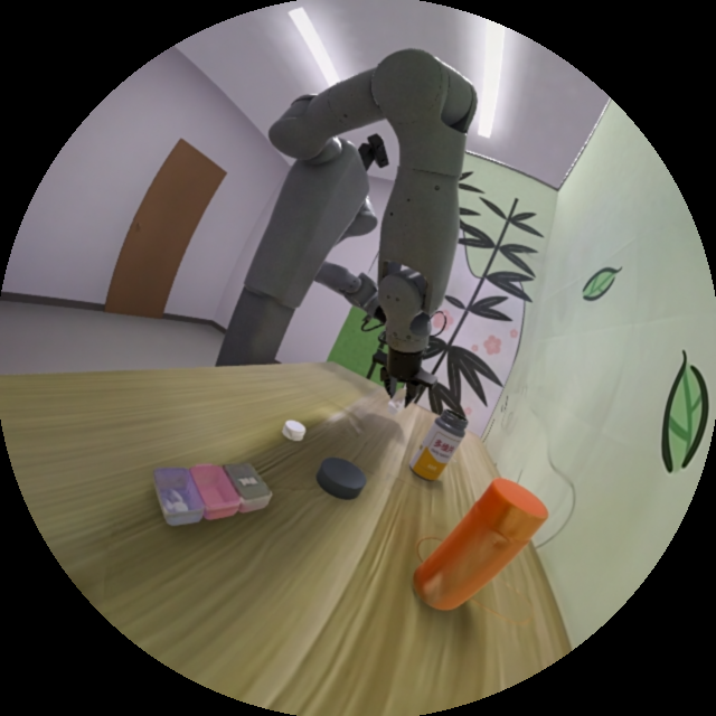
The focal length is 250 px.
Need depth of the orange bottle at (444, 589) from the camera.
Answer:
Roughly 4in
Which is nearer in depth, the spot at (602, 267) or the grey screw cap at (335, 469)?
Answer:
The grey screw cap at (335, 469)
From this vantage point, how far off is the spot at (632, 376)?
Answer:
Roughly 7in
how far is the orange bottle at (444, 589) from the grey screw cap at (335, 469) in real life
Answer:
Roughly 6in
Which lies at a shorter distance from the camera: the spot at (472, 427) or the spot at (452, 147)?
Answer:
The spot at (452, 147)
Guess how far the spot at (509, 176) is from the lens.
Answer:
Roughly 28in
